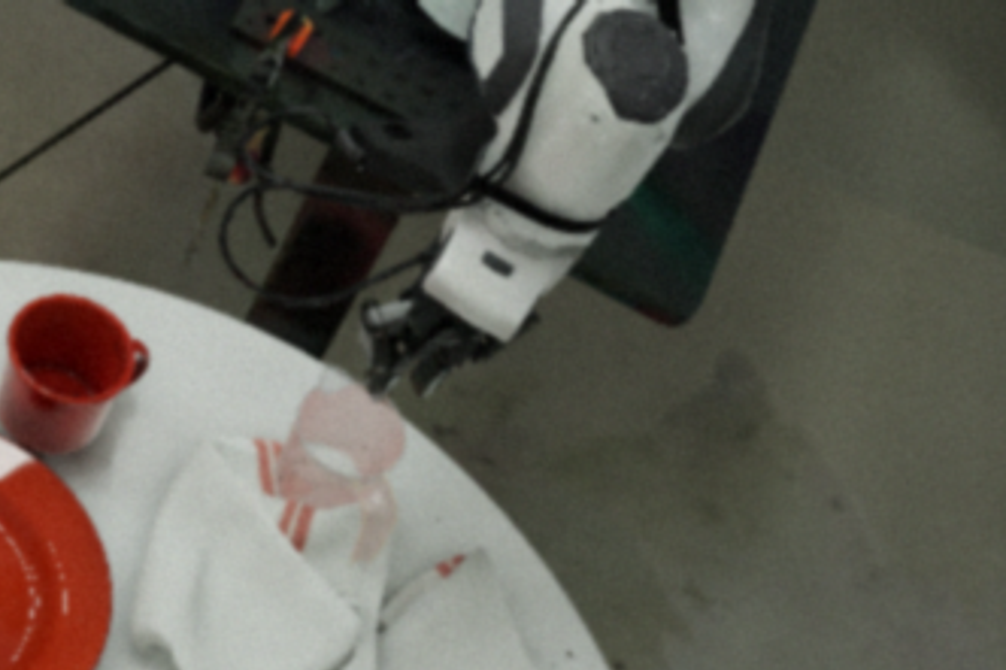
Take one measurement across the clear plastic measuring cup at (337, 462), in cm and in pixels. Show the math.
Real size ~ 8.9 cm
Endpoints: (291, 432), (396, 500)
Apparent size = sqrt((396 - 291)**2 + (500 - 432)**2) = 125 px
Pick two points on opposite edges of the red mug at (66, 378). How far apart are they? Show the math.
Real size ~ 8.9 cm
Endpoints: (9, 332), (108, 411)
Apparent size = sqrt((108 - 9)**2 + (411 - 332)**2) = 127 px
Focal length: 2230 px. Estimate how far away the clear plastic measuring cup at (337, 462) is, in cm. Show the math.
Depth = focal length * real size / apparent size = 2230 * 8.9 / 125 = 158.8 cm
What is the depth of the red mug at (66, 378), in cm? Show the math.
Depth = focal length * real size / apparent size = 2230 * 8.9 / 127 = 156.3 cm
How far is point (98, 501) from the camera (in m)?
1.595
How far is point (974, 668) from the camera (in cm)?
275.1
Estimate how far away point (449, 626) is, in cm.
159.0
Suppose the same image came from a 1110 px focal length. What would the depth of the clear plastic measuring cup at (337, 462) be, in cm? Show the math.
Depth = focal length * real size / apparent size = 1110 * 8.9 / 125 = 79.0 cm
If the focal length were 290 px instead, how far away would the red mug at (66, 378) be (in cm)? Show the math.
Depth = focal length * real size / apparent size = 290 * 8.9 / 127 = 20.3 cm
